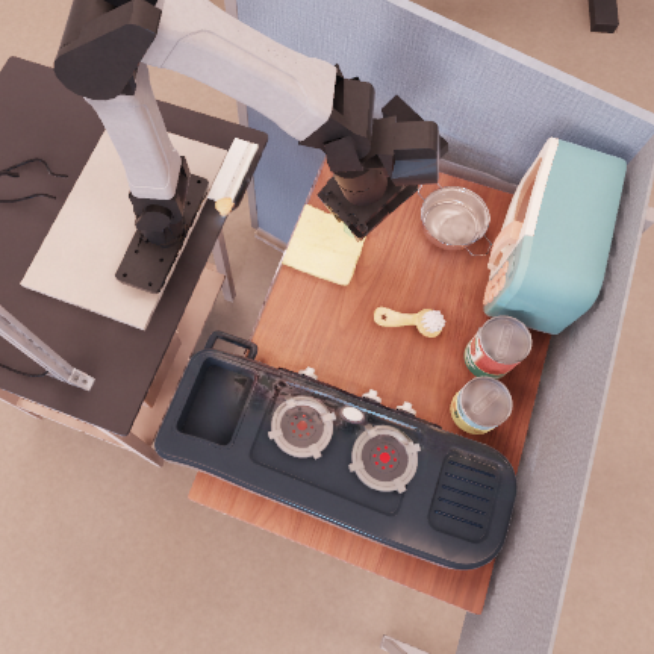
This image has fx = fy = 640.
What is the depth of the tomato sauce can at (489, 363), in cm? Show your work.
Actual size ~ 6.4 cm
Opposite edges: (464, 348), (505, 374)
Size in the image = sqrt((505 - 464)**2 + (374 - 348)**2) = 49 px
Distance from the camera = focal length * actual size / size in the image = 640 * 6.4 / 49 = 83.6 cm
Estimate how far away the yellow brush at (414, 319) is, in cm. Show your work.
Actual size ~ 9.8 cm
Opposite edges: (374, 312), (443, 325)
Size in the image = sqrt((443 - 374)**2 + (325 - 312)**2) = 70 px
Distance from the camera = focal length * actual size / size in the image = 640 * 9.8 / 70 = 89.6 cm
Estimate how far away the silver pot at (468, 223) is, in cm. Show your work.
Actual size ~ 9.5 cm
Opposite edges: (422, 221), (488, 218)
Size in the image = sqrt((488 - 422)**2 + (221 - 218)**2) = 66 px
Distance from the camera = focal length * actual size / size in the image = 640 * 9.5 / 66 = 92.1 cm
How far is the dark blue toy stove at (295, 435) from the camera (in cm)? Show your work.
Actual size ~ 44.8 cm
Opposite edges: (177, 389), (511, 519)
Size in the image = sqrt((511 - 177)**2 + (519 - 389)**2) = 358 px
Distance from the camera = focal length * actual size / size in the image = 640 * 44.8 / 358 = 80.1 cm
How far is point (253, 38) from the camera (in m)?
0.579
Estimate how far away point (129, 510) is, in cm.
152.9
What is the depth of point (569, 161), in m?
0.816
